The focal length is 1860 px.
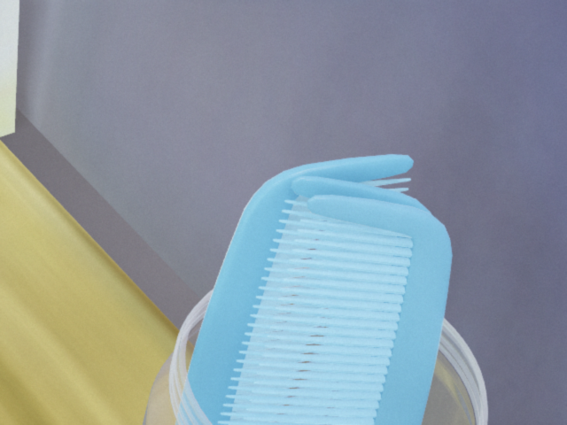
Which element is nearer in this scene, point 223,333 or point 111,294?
point 223,333

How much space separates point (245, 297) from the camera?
49.4 centimetres

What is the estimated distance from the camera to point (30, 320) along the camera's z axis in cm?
69.1

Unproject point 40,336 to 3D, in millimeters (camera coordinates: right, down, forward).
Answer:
(-90, 46, 686)

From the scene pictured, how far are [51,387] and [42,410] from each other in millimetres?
12

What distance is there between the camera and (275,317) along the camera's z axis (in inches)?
19.22

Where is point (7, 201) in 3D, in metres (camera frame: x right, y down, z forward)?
(-0.109, -0.004, 0.735)

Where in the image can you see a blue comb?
[422, 328]

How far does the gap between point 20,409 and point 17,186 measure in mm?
117

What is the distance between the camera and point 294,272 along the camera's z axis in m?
0.482

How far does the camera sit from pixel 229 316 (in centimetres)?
49.6

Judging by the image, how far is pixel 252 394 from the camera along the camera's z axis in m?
0.517

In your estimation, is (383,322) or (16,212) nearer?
(383,322)

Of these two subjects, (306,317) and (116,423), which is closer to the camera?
(306,317)

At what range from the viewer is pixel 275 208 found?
0.481m

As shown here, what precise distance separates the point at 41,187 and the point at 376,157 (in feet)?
0.941

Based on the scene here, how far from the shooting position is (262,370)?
1.661ft

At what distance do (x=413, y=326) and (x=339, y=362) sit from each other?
2.2 centimetres
